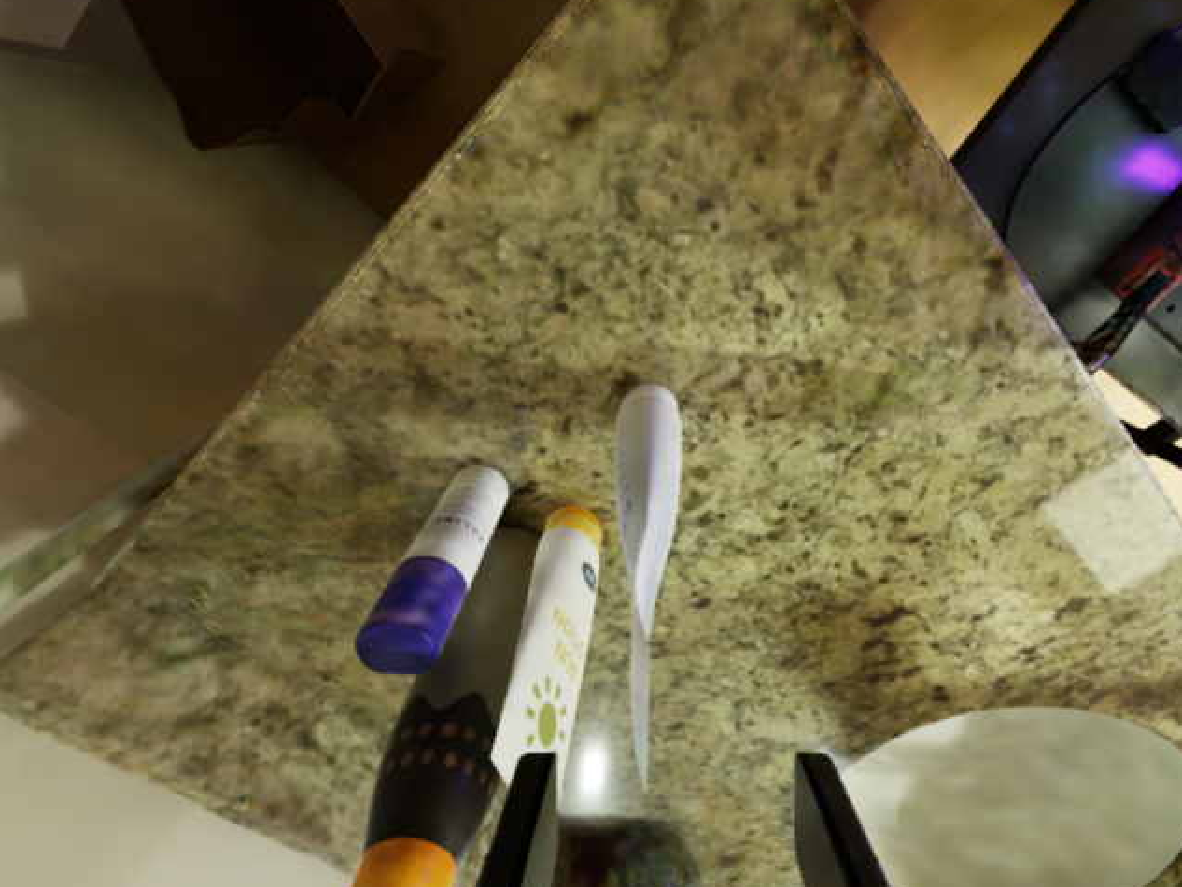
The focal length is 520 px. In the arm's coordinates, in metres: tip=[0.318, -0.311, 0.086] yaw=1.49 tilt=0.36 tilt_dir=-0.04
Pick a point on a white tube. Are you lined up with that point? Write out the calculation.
White tube: at (562, 643)
Where the gripper would land: (663, 524)
Error right in the picture ~ -0.045 m
Error up in the picture ~ -0.087 m
Picture right, in the arm's axes = (cos(yaw), sin(yaw)) = (cos(1.49), sin(1.49)) = (0.081, 0.997)
Picture up, in the arm's axes = (-sin(yaw), cos(yaw)) = (-0.997, 0.081)
Move = error right * picture right + error up * picture up = -0.045 * (0.081, 0.997) + (-0.087) * (-0.997, 0.081) = (0.083, -0.052) m
Goal = tip + move = (0.318, -0.311) + (0.083, -0.052) = (0.401, -0.363) m
Distance to move = sqrt(0.083**2 + (-0.052)**2) = 0.098 m
Lined up (within 0.02 m)? 0.098 >= 0.02, so no
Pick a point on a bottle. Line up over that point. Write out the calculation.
Bottle: at (462, 508)
Where the gripper would land: (663, 524)
Error right in the picture ~ -0.104 m
Error up in the picture ~ -0.049 m (as if seen from straight overhead; perspective puts the point's pixel above the landing spot)
Picture right, in the arm's axes = (cos(yaw), sin(yaw)) = (cos(1.49), sin(1.49)) = (0.081, 0.997)
Picture up, in the arm's axes = (-sin(yaw), cos(yaw)) = (-0.997, 0.081)
Move = error right * picture right + error up * picture up = -0.104 * (0.081, 0.997) + (-0.049) * (-0.997, 0.081) = (0.040, -0.108) m
Goal = tip + move = (0.318, -0.311) + (0.040, -0.108) = (0.358, -0.419) m
Distance to move = sqrt(0.040**2 + (-0.108)**2) = 0.115 m
Lined up to begin with (within 0.02 m)? 0.115 >= 0.02, so no
